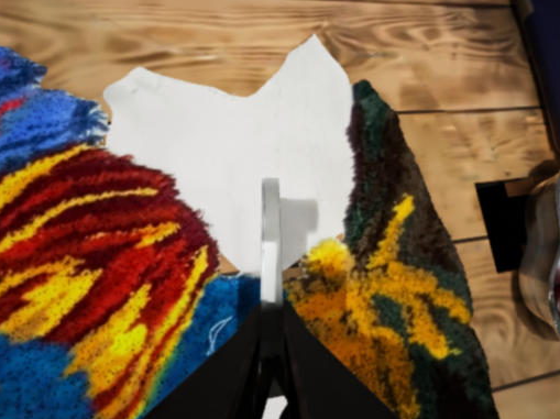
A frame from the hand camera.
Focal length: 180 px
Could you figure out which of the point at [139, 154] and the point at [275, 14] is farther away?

the point at [275, 14]

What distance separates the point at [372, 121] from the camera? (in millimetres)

215 mm

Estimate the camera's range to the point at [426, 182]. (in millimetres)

221 mm

